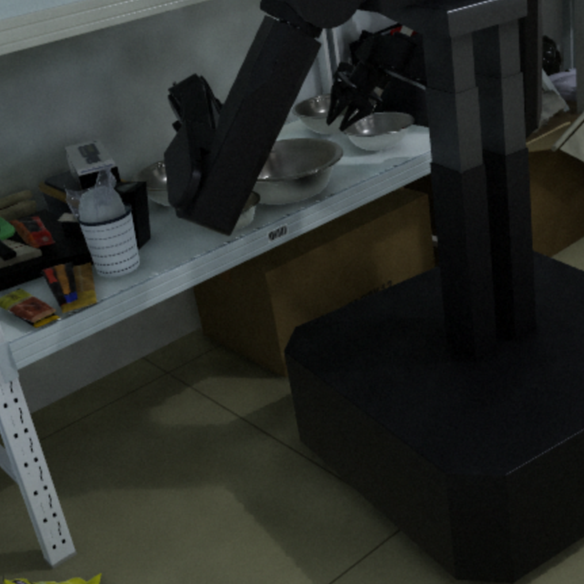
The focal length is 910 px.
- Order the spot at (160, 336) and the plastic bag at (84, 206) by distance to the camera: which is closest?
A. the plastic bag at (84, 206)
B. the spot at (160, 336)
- A.
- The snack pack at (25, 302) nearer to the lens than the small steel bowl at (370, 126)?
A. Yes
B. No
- A.
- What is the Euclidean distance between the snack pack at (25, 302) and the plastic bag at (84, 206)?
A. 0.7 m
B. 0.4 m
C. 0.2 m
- C.
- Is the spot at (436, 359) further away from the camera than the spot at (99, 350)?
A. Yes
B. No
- B.
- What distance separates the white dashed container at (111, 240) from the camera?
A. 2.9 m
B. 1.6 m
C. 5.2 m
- B.
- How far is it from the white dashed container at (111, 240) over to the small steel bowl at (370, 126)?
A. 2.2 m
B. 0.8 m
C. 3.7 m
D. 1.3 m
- B.
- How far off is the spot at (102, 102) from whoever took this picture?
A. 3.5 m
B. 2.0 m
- B.
